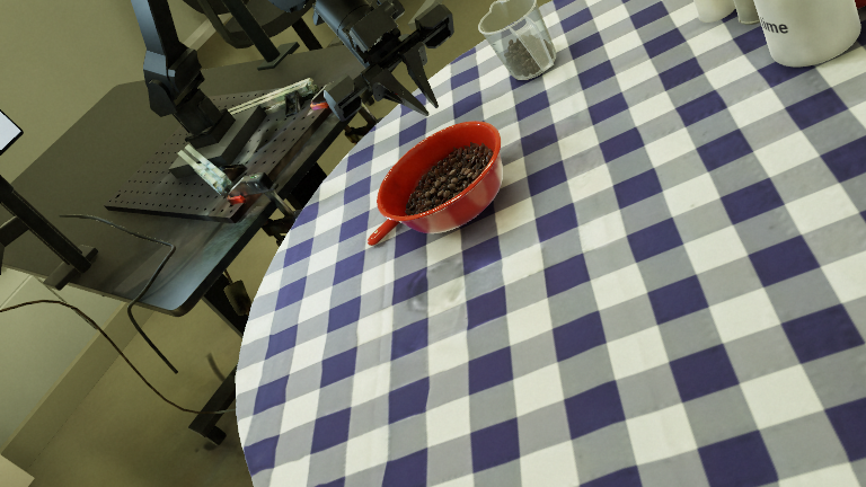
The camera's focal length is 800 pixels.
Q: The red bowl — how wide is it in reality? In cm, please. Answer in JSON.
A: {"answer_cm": 14.6}
